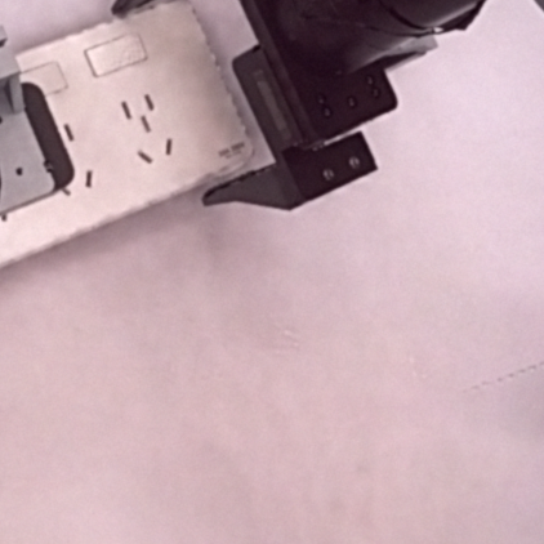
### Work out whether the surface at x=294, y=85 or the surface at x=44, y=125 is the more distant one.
The surface at x=294, y=85

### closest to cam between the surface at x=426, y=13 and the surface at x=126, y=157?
The surface at x=426, y=13

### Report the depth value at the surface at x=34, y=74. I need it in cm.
72.0 centimeters

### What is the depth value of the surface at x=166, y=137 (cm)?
74.6 centimeters

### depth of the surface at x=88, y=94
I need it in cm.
73.1 centimeters

